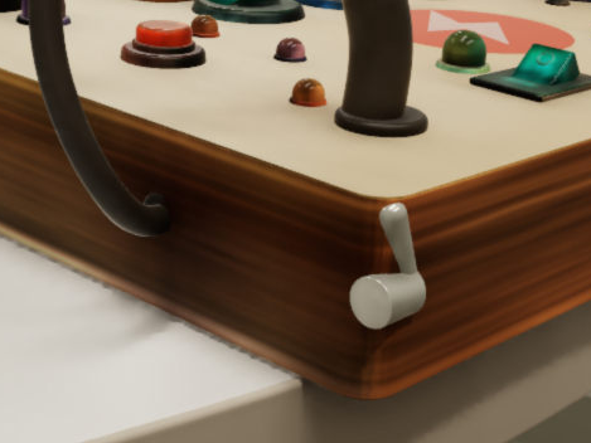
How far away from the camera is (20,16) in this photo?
0.251 m

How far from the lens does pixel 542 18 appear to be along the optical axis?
0.289 metres

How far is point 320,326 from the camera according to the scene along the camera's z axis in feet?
0.585

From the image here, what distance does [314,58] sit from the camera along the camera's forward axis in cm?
23.8

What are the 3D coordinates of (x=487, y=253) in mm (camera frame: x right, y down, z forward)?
(27, 5, 187)

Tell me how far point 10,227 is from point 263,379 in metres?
0.063

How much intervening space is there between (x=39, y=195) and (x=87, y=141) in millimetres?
40

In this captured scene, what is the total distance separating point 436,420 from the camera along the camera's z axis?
20.7cm

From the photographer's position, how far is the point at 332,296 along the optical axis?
0.576 ft

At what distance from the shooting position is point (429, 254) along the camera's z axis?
176 mm

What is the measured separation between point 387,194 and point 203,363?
3.8cm

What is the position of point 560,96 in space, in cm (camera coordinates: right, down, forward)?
(4.4, -2.1, 22.2)

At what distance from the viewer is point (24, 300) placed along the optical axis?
204 mm

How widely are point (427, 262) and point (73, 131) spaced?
0.164 ft

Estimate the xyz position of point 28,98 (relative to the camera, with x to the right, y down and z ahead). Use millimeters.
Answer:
(-42, -19, 214)

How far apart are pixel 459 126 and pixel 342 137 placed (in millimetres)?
21

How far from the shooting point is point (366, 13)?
189 millimetres
